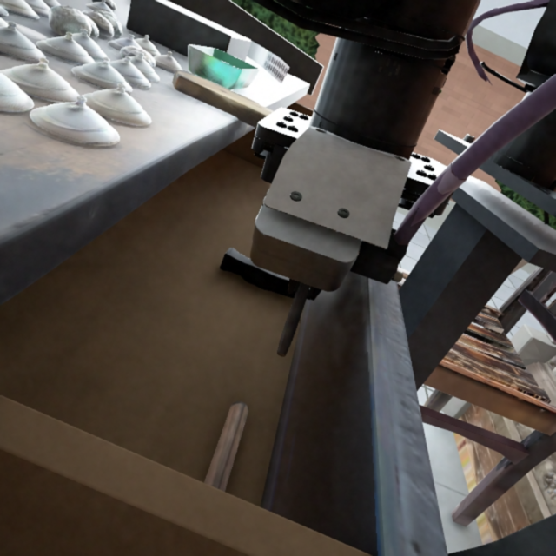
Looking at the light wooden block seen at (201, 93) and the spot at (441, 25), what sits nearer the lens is the spot at (441, 25).
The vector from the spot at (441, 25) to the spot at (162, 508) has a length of eight inches.
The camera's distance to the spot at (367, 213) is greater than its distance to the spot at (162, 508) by three inches.
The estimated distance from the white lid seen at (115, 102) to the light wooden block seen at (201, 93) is four inches.
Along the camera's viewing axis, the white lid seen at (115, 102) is seven inches out.
